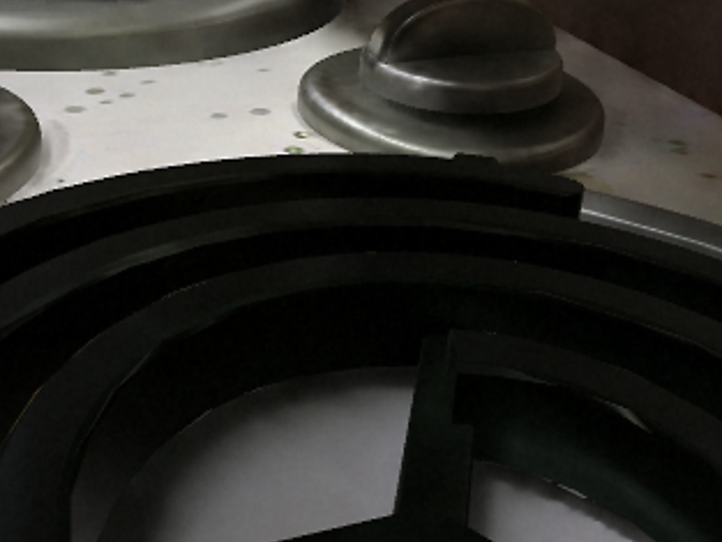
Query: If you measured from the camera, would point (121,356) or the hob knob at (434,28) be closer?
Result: Point (121,356) is nearer the lens.
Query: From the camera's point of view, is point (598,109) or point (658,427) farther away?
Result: The farther one is point (598,109).
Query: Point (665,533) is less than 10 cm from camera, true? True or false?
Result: true
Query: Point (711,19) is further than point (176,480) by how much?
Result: 10 cm, approximately.
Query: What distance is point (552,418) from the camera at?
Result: About 7 cm.
